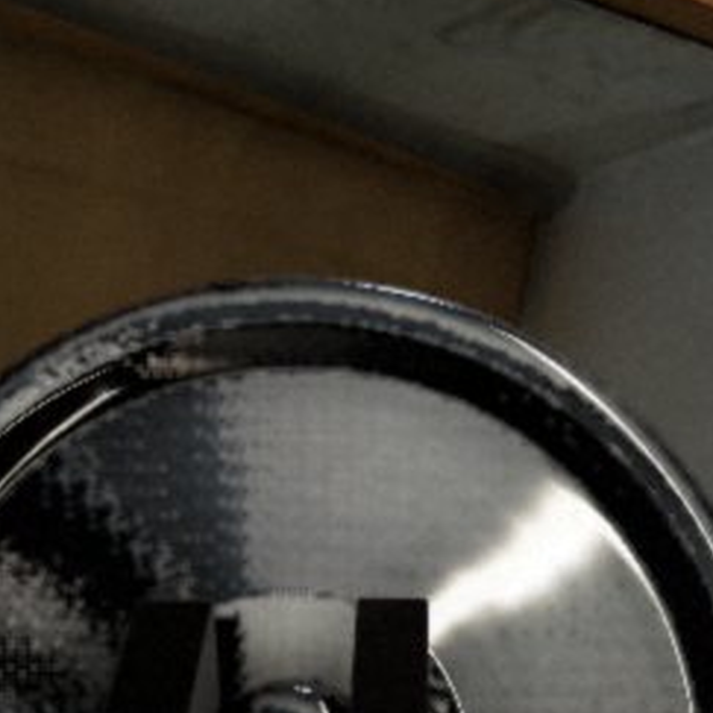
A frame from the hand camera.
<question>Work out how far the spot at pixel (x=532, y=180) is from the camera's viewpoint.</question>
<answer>38.7 cm</answer>
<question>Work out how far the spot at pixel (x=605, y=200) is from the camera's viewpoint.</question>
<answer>37.0 cm</answer>
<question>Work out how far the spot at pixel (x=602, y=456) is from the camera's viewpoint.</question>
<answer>17.3 cm</answer>
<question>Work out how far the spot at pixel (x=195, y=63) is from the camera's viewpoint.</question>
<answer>34.3 cm</answer>
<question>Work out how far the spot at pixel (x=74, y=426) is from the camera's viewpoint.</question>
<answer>17.8 cm</answer>
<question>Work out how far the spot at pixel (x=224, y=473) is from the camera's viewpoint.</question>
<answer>17.6 cm</answer>
